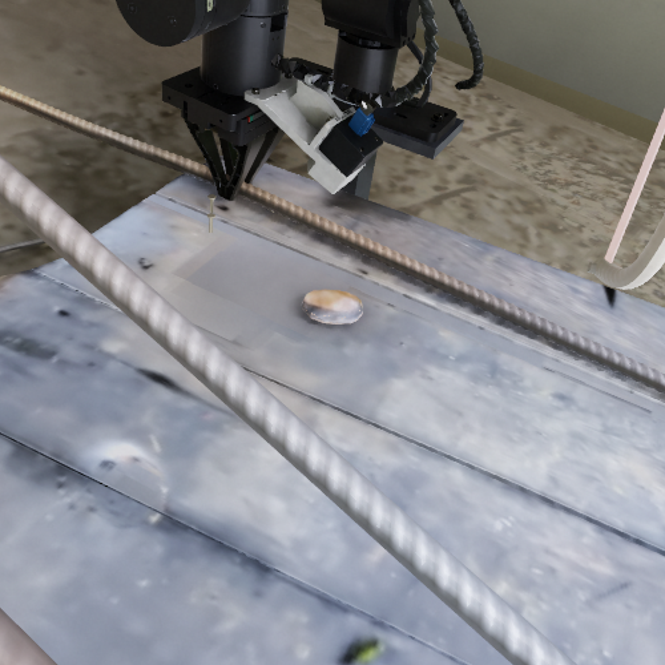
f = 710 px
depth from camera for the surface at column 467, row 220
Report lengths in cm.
Approximately 158 centimetres.

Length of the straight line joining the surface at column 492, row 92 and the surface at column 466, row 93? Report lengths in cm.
Approximately 10 centimetres.

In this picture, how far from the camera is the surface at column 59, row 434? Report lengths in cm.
Approximately 38 centimetres.

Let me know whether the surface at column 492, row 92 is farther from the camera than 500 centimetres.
No.

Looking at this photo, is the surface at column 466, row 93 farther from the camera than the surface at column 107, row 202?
Yes.

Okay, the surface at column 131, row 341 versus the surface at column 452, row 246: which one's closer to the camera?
The surface at column 131, row 341.

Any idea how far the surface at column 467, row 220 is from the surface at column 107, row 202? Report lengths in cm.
Approximately 77 centimetres.

